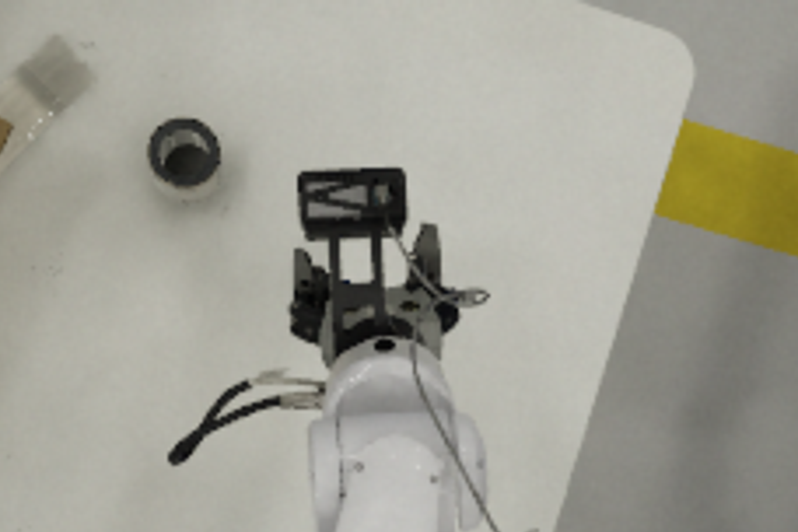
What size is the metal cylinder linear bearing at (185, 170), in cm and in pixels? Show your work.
Physical size ≈ 6.3 cm
Opposite edges: (185, 116), (185, 202)
Size in the image = 202 - 116 = 86 px
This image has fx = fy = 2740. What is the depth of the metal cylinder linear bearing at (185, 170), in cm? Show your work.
Depth = focal length · physical size / size in the image = 2740 · 6.3 / 86 = 200.7 cm
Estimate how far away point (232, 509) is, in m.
2.022
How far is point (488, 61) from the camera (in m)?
2.060
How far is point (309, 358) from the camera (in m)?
2.034
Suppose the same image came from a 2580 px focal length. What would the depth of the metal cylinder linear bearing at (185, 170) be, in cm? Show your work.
Depth = focal length · physical size / size in the image = 2580 · 6.3 / 86 = 189.0 cm
